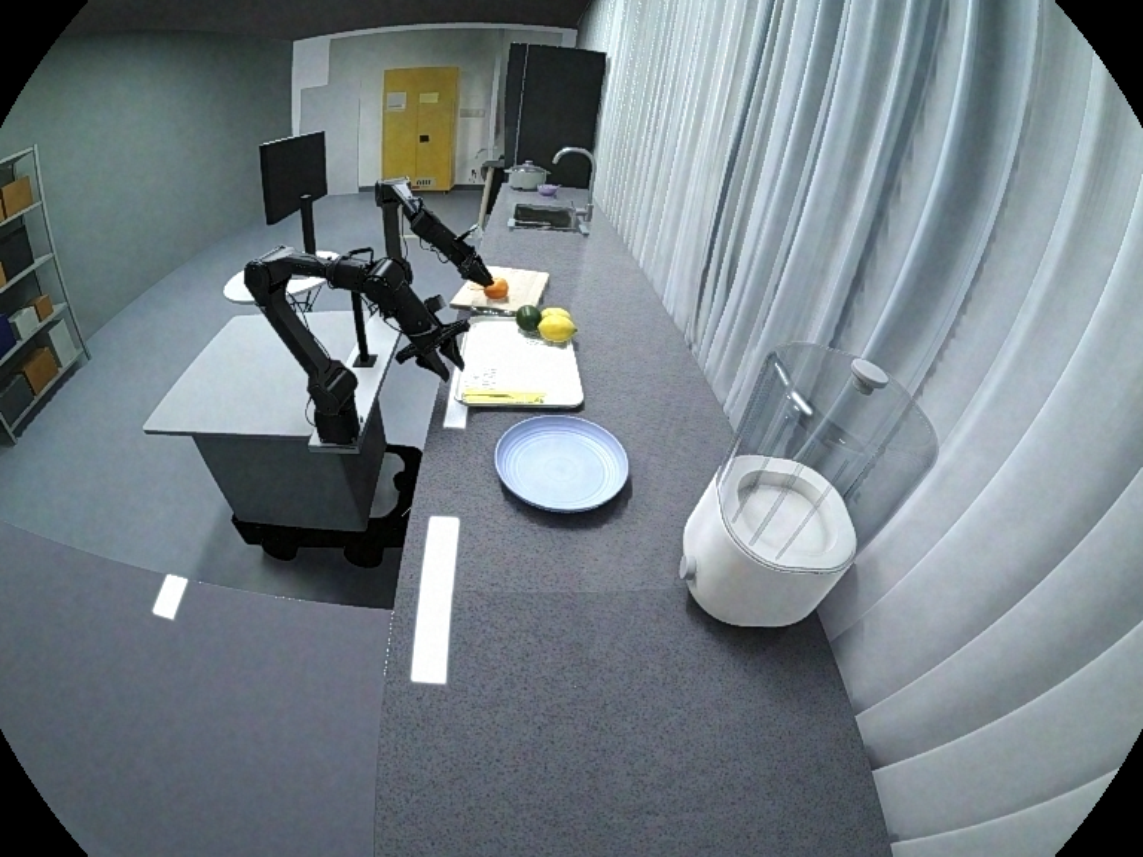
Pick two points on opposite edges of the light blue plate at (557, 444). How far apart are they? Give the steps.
Physical size ≈ 21.8 cm
Edges: (495, 464), (627, 464)
Apparent size = 627 - 495 = 132 px
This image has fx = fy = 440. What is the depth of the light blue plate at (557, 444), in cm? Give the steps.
Depth = focal length × physical size / apparent size = 440 × 21.8 / 132 = 72.7 cm
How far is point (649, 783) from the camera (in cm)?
38.2
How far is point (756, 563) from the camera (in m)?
0.450
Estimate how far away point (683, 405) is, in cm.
94.0
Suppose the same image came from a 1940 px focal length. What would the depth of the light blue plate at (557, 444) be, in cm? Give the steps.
Depth = focal length × physical size / apparent size = 1940 × 21.8 / 132 = 320.4 cm
